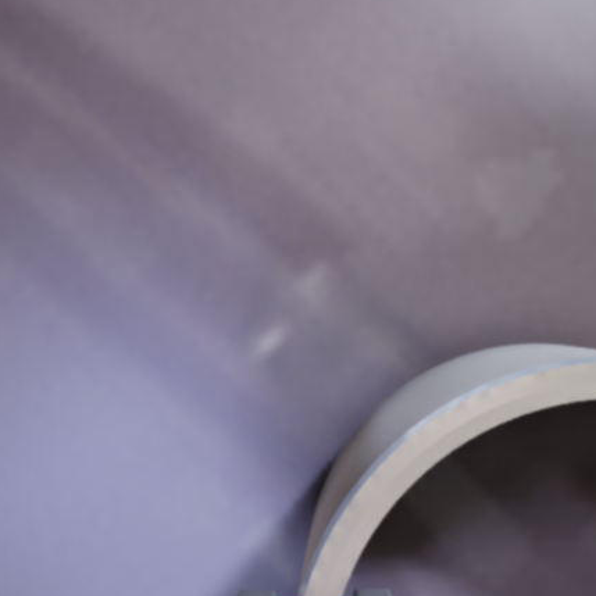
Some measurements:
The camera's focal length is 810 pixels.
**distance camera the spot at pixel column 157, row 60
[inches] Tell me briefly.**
About 6.1 in from the camera.

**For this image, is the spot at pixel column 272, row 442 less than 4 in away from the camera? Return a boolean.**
False

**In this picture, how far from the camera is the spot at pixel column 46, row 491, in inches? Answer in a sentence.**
The spot at pixel column 46, row 491 sits about 6.1 in away.

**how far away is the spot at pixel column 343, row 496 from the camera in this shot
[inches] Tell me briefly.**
Depth: 4.2 in.

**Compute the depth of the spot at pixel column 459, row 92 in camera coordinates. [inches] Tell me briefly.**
Around 6.0 in.

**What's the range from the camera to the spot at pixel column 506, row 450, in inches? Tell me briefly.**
The depth is 6.0 in.

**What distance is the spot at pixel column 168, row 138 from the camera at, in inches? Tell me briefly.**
6.1 in or so.

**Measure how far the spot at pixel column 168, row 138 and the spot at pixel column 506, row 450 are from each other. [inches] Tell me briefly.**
approx 3.5 in

